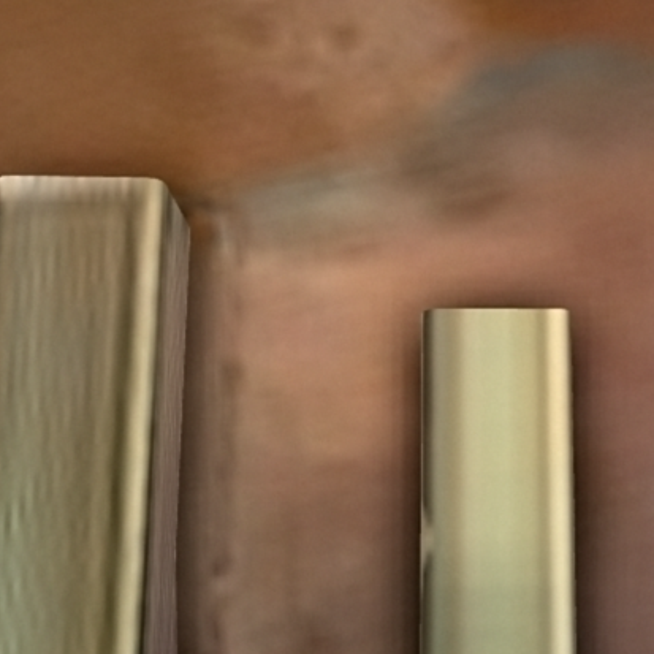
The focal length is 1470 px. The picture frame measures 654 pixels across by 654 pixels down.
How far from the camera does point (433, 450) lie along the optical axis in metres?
0.115

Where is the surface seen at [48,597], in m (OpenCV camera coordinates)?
(-0.019, 0.018, 0.102)

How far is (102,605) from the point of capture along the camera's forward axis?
0.102m

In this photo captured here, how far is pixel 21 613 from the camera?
4.01 inches

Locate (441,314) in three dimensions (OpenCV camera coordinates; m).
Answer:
(0.009, -0.001, 0.118)

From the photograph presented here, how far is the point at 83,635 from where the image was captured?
0.332 feet

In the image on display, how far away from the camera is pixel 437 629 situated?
0.111 metres

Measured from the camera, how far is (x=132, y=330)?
0.350 feet

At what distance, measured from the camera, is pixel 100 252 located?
0.356 ft

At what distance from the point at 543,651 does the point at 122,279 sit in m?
0.041

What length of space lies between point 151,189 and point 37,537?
2.6 centimetres

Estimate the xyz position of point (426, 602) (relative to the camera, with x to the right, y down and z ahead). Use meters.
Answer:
(0.008, 0.021, 0.112)

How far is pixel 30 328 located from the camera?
10.7 centimetres

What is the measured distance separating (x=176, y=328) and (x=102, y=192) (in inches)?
0.46

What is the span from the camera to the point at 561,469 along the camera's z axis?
11.3 centimetres
